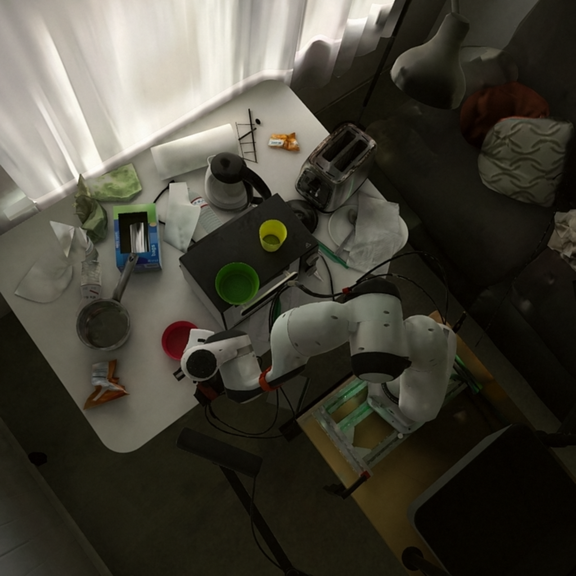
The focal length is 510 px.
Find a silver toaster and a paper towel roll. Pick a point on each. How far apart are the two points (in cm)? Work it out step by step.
Silver toaster: pixel (328, 175), depth: about 159.8 cm
Paper towel roll: pixel (197, 144), depth: about 165.9 cm
Difference in the image plane: about 43.5 cm
Depth difference = 165.9 - 159.8 = 6.1 cm
Distance = sqrt(difference in the image plane^2 + depth difference^2) = sqrt(43.5^2 + 6.1^2) = 43.9 cm
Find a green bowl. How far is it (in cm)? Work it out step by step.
Location: (231, 279)
Opposite edges: (222, 268), (252, 298)
Apparent span = sqrt((252 - 222)^2 + (298 - 268)^2) = 42 px
True span: about 12.0 cm
Depth = focal length * true span / apparent span = 510 * 12.0 / 42 = 145.7 cm
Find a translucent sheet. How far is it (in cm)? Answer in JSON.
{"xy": [52, 271], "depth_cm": 155.1}
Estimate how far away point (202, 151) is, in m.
1.66
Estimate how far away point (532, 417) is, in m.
2.42
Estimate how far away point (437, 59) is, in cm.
122.8
